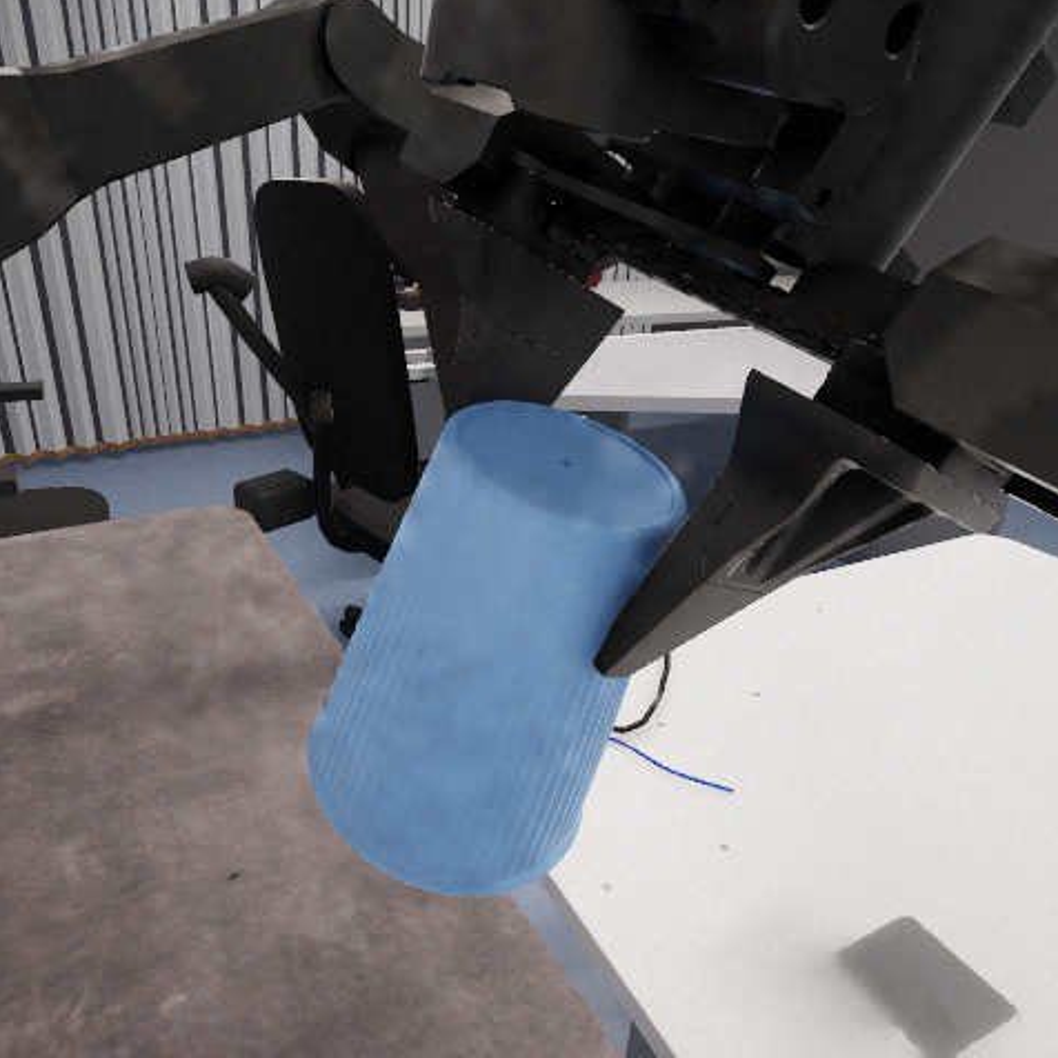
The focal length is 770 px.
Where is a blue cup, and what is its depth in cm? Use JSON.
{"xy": [579, 516], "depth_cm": 15.8}
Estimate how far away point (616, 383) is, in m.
1.490
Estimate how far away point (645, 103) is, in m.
0.105
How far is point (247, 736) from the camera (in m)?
0.527
